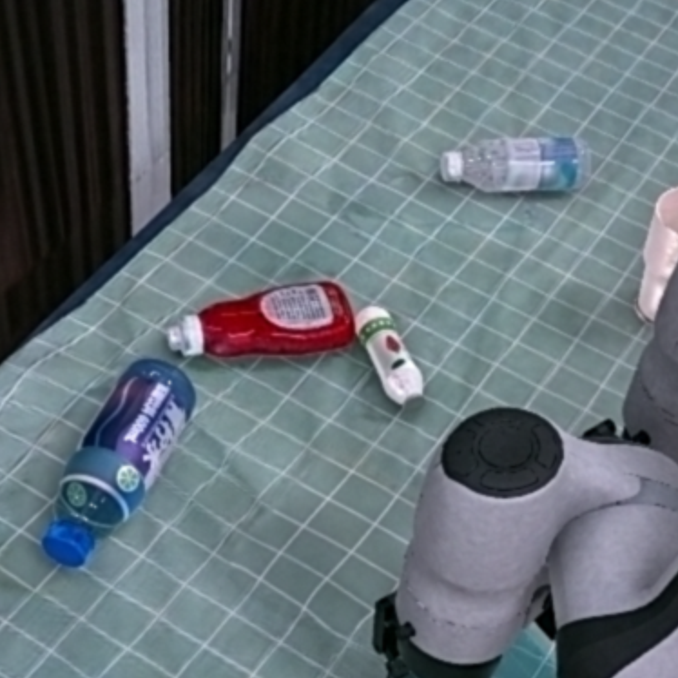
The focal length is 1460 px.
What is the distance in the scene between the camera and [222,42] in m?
2.195

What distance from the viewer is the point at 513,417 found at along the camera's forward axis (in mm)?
869

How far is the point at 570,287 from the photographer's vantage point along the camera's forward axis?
1505 mm

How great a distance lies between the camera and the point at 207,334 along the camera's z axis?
1.366 metres

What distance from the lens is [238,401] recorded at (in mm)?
1361

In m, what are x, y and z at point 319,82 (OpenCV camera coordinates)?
(-0.021, -0.291, 1.704)

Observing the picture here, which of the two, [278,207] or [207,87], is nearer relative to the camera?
[278,207]

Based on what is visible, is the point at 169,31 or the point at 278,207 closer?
the point at 278,207

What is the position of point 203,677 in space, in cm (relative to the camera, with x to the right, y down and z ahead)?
(-10.8, 27.0, 115.7)

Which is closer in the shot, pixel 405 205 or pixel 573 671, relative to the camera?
pixel 573 671

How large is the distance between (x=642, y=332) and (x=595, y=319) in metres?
0.049

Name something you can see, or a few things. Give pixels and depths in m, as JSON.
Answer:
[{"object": "small white bottle", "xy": [376, 339], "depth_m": 1.387}, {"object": "blue plastic bottle", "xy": [136, 445], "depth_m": 1.232}, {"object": "red ketchup bottle", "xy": [280, 321], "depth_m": 1.375}, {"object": "clear plastic bottle", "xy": [561, 160], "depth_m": 1.567}]

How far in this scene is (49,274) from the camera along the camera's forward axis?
1947 mm

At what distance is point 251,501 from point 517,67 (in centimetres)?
72.2

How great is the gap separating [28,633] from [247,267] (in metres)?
0.467

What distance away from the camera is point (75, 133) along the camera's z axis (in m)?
1.838

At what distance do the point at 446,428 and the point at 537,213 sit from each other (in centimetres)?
33.0

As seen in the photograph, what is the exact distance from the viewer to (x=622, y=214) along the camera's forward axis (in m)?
1.590
